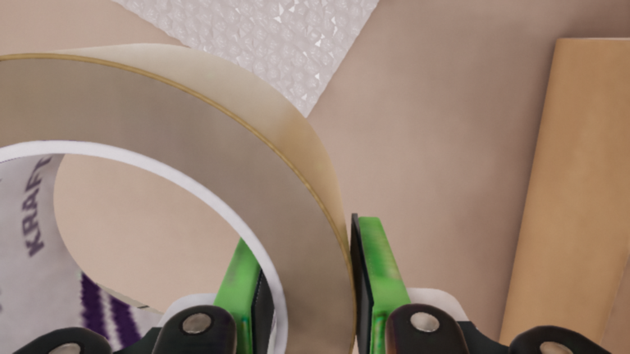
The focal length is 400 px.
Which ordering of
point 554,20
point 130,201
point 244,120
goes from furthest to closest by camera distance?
1. point 130,201
2. point 554,20
3. point 244,120

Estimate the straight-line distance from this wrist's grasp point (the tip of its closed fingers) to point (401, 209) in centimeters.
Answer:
21.6

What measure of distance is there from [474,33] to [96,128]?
0.263 m

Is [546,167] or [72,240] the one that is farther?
[72,240]

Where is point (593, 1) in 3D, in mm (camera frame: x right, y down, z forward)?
(184, -117, 263)

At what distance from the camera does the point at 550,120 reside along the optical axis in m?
0.276

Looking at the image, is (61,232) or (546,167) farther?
(61,232)

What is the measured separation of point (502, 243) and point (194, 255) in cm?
25.5

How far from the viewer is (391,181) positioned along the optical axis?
0.308 metres

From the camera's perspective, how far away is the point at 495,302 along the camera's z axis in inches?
13.62

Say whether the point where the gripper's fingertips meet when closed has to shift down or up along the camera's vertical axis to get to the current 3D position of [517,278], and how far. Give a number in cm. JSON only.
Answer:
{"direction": "down", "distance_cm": 6.1}

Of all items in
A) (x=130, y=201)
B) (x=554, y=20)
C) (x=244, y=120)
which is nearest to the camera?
(x=244, y=120)

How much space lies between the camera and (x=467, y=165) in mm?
303

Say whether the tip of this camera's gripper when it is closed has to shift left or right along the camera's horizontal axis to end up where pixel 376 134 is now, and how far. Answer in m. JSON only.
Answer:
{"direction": "right", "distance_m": 0.046}

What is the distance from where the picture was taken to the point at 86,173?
30.7 cm

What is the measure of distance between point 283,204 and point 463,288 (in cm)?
30.9

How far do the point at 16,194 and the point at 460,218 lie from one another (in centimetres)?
29.0

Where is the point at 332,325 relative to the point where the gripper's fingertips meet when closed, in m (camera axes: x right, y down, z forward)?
(0.004, 0.011, -0.024)

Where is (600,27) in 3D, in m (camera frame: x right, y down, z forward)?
(0.193, -0.101, 0.268)

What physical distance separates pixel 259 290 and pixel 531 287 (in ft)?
0.956

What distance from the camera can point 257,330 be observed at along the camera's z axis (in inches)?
3.07

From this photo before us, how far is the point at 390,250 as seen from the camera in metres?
0.092

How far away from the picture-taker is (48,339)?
0.063 m

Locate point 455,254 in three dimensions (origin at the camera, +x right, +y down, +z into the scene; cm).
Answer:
(11.7, 6.4, 33.0)

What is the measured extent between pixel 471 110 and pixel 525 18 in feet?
0.223

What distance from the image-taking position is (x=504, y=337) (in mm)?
348
